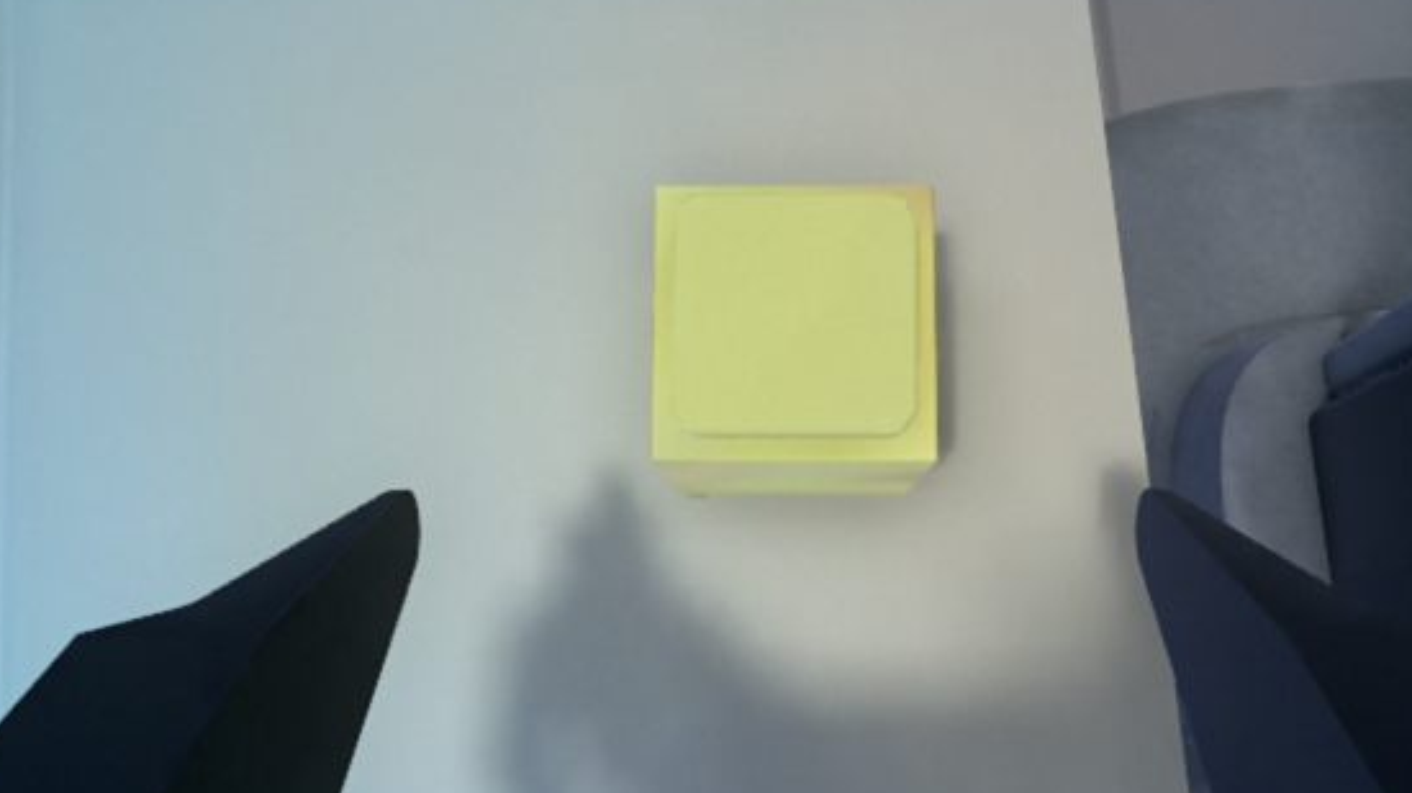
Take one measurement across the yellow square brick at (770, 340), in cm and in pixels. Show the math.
Actual size ≈ 3.1 cm
Edges: (652, 340), (936, 340)
Size in pixels = 936 - 652 = 284 px
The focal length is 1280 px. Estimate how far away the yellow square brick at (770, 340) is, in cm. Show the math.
Depth = focal length × actual size / size in pixels = 1280 × 3.1 / 284 = 14.0 cm
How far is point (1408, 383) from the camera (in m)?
0.45
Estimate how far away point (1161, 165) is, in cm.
68.0
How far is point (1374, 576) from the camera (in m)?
0.51
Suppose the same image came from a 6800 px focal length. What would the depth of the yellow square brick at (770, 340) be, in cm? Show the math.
Depth = focal length × actual size / size in pixels = 6800 × 3.1 / 284 = 74.2 cm
